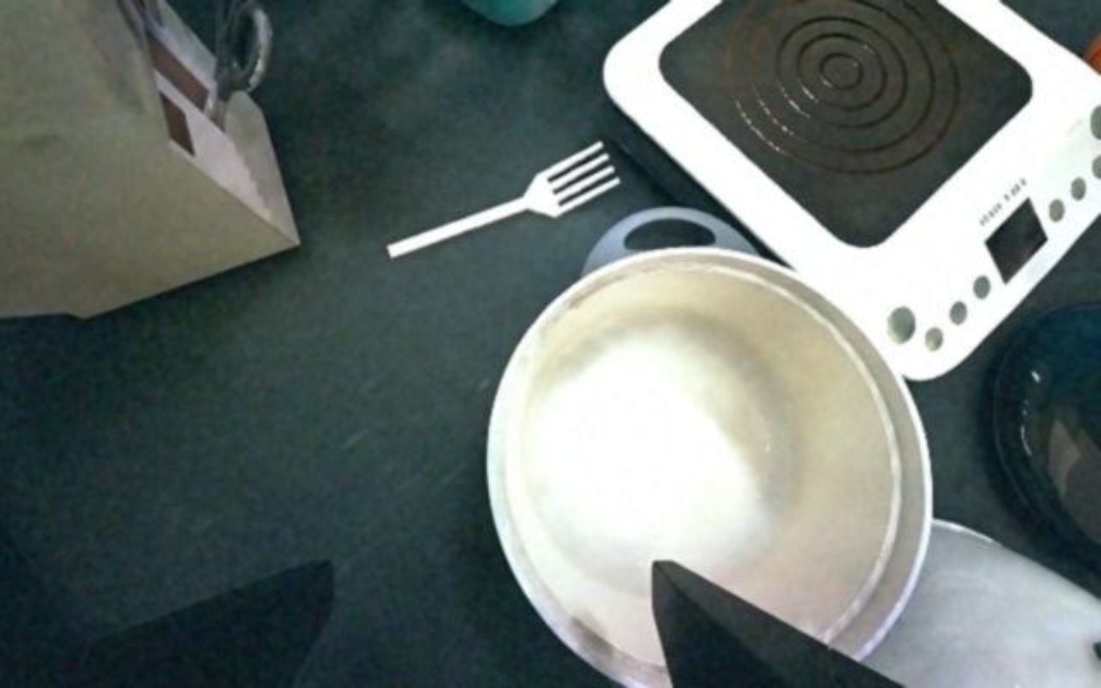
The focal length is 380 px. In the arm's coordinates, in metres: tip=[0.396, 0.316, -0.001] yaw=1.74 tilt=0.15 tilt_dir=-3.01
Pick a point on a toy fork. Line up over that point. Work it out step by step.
Toy fork: pixel (535, 198)
Spot straight below the gripper: (520, 504)
Gap right in the picture ≈ 0.005 m
Gap up in the picture ≈ 0.133 m
Picture right, in the arm's axes = (cos(yaw), sin(yaw)) = (cos(1.74), sin(1.74)) = (-0.168, 0.986)
Picture up, in the arm's axes = (-sin(yaw), cos(yaw)) = (-0.986, -0.168)
Move = gap right * picture right + gap up * picture up = 0.005 * (-0.168, 0.986) + 0.133 * (-0.986, -0.168) = (-0.132, -0.017) m
Goal = tip + move = (0.396, 0.316) + (-0.132, -0.017) = (0.264, 0.299) m
Length of the move = sqrt((-0.132)^2 + (-0.017)^2) = 0.133 m
Lined up before moving (within 0.02 m)? 0.133 >= 0.02, so no
